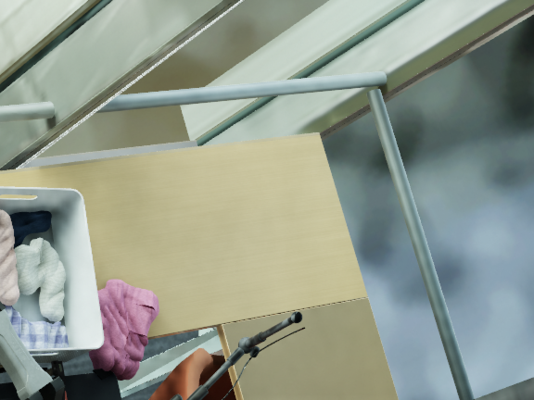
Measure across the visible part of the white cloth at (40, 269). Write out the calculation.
Real span: about 18.5 cm
Endpoints: (37, 237), (45, 317)
Span in the image = sqrt((45 - 37)^2 + (317 - 237)^2) = 80 px
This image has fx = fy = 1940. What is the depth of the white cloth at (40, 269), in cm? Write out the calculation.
Distance = focal length * real span / span in the image = 1940 * 18.5 / 80 = 448.6 cm
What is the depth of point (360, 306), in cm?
502.0
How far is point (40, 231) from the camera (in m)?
4.527
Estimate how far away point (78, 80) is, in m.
4.381
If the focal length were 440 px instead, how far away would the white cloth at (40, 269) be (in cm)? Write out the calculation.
Distance = focal length * real span / span in the image = 440 * 18.5 / 80 = 101.8 cm
